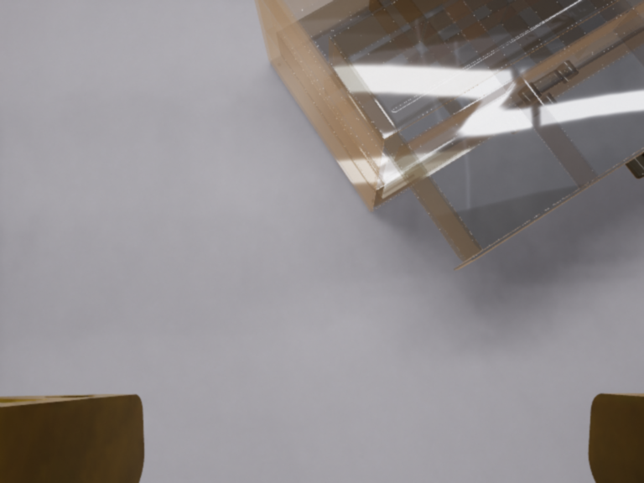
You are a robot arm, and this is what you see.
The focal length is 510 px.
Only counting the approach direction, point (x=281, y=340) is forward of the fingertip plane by 21.8cm.
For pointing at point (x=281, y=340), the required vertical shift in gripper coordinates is down.
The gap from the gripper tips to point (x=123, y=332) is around 26.4cm.
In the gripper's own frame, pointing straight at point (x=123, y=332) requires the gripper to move down.
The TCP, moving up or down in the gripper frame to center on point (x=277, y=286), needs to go 2.5cm down.
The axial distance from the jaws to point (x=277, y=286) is 23.1cm.
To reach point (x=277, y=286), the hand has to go left.
